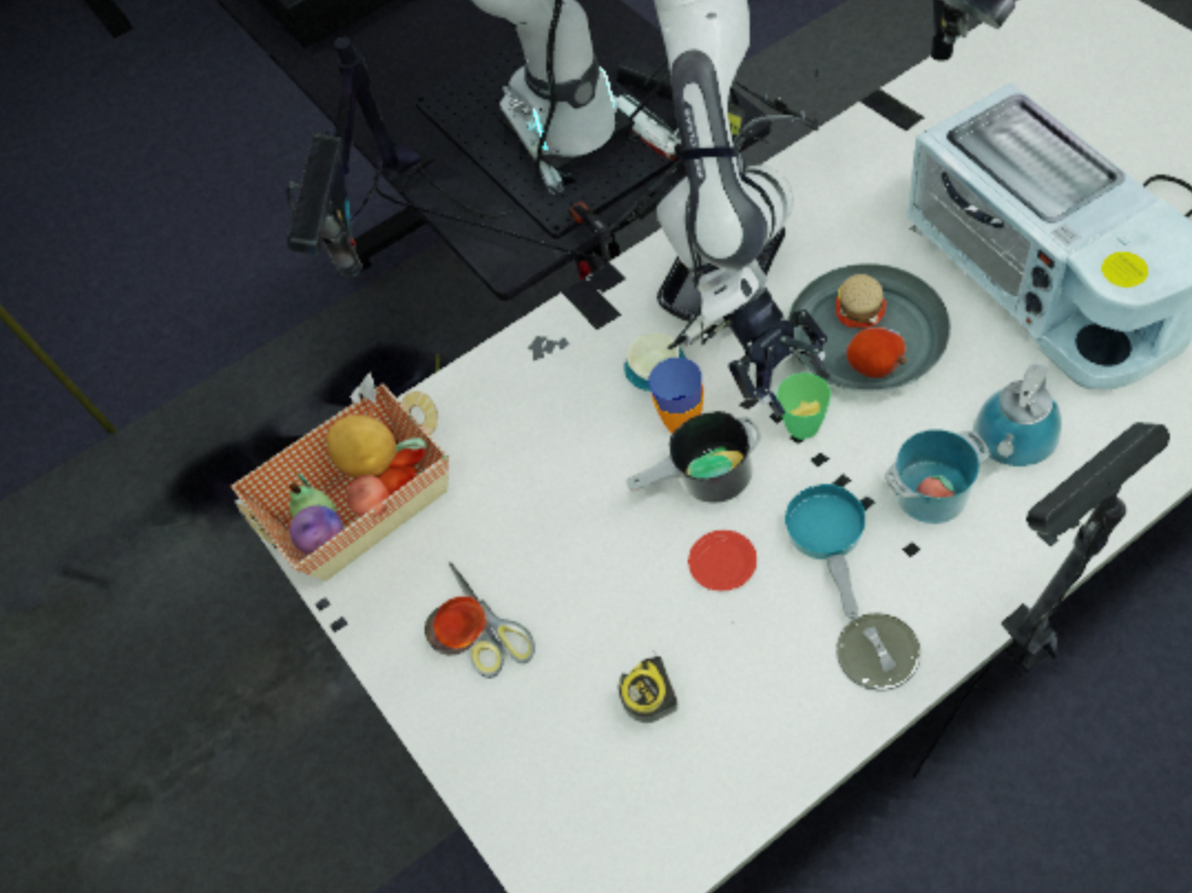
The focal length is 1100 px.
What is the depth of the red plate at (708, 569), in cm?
157.6
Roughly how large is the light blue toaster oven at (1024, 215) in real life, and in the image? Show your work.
Physical span: about 50.9 cm
Opposite edges: (920, 133), (1189, 346)
Span in the image = sqrt((1189 - 920)^2 + (346 - 133)^2) = 343 px
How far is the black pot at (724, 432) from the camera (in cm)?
162.2
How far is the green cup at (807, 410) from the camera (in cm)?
161.6
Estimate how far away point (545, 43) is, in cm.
170.6
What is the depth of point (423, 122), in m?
2.014
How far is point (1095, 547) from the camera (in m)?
1.198
